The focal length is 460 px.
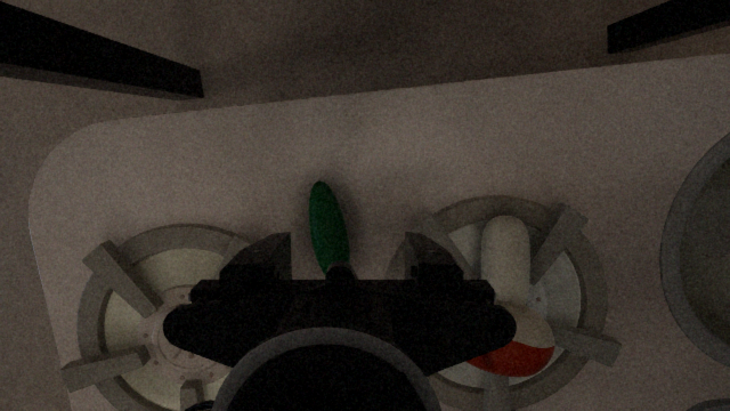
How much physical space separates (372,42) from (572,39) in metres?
0.357

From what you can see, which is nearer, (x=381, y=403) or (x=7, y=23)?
(x=381, y=403)

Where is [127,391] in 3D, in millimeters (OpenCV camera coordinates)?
(-139, 108, 267)

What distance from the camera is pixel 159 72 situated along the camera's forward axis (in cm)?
64.4

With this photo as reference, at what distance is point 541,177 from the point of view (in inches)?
9.94

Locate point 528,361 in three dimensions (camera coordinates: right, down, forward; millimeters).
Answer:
(74, 70, 206)

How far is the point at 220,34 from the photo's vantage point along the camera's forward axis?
80.8 cm

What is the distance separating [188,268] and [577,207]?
22.1 cm

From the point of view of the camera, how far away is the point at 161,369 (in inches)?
10.32

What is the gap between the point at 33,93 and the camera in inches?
32.34

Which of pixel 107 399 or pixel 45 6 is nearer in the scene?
pixel 107 399

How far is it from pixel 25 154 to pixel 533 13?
0.956 meters

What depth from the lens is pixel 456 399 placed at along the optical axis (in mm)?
268

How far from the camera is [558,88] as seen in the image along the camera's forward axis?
24.4 centimetres

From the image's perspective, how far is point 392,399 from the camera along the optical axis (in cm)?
8.4

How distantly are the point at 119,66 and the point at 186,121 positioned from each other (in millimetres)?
369

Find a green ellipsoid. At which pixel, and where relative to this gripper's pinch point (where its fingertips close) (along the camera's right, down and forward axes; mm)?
(323,199), offset (-14, -27, 37)

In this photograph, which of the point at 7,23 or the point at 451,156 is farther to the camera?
the point at 7,23
